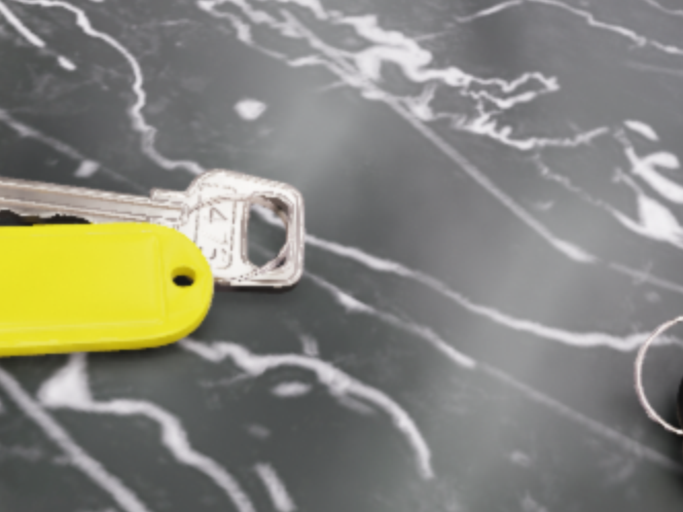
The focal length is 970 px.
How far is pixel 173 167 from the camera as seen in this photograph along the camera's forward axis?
0.529 ft

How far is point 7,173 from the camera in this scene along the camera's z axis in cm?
15.3

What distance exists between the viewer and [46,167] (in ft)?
0.51

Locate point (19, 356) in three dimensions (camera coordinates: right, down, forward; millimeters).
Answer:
(-45, 14, 131)

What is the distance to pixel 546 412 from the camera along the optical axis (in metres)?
0.14

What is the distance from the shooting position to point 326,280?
152 millimetres

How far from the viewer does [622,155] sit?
0.617 feet

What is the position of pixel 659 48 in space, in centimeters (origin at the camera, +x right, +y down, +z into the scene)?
(6.6, -4.3, 21.4)

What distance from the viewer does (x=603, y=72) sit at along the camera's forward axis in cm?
20.4

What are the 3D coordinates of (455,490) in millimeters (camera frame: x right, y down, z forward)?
(16, 32, 132)

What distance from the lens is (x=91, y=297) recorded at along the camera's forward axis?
13.4 centimetres

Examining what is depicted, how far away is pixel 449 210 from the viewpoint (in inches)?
6.63
